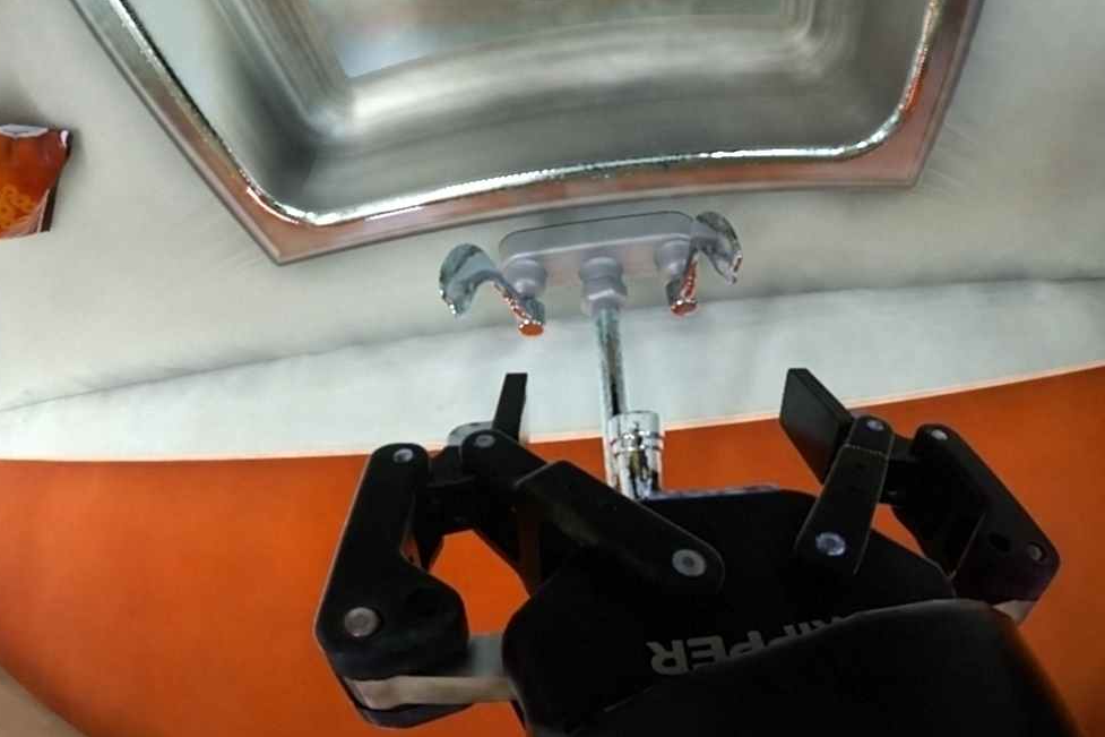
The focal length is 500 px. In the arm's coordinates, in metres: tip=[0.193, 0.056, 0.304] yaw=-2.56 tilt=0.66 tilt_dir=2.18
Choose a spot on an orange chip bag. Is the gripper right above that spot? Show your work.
Orange chip bag: pixel (29, 163)
Spot straight below the gripper: (589, 33)
Offset right in the picture ≈ -0.365 m
Offset up in the picture ≈ 0.066 m (measured parallel to the ground, though from here the point appears below the landing spot)
Picture right, in the arm's axes = (cos(yaw), sin(yaw)) = (cos(-2.56), sin(-2.56)) = (-0.836, -0.549)
Picture up, in the arm's axes = (-sin(yaw), cos(yaw)) = (0.549, -0.836)
Move = offset right × picture right + offset up × picture up = -0.365 × (-0.836, -0.549) + 0.066 × (0.549, -0.836) = (0.341, 0.145) m
New position = tip + move = (0.193, 0.056) + (0.341, 0.145) = (0.534, 0.201) m
Distance to move = √(0.341² + 0.145²) = 0.371 m
Lined up (within 0.02 m)? 0.371 ≥ 0.02, so no
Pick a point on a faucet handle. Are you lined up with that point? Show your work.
Faucet handle: pixel (460, 264)
Spot straight below the gripper: (589, 33)
Offset right in the picture ≈ -0.076 m
Offset up in the picture ≈ -0.029 m
Picture right, in the arm's axes = (cos(yaw), sin(yaw)) = (cos(-2.56), sin(-2.56)) = (-0.836, -0.549)
Picture up, in the arm's axes = (-sin(yaw), cos(yaw)) = (0.549, -0.836)
Move = offset right × picture right + offset up × picture up = -0.076 × (-0.836, -0.549) + (-0.029) × (0.549, -0.836) = (0.048, 0.066) m
New position = tip + move = (0.193, 0.056) + (0.048, 0.066) = (0.241, 0.122) m
Distance to move = √(0.048² + 0.066²) = 0.082 m
Lined up (within 0.02 m)? 0.082 ≥ 0.02, so no
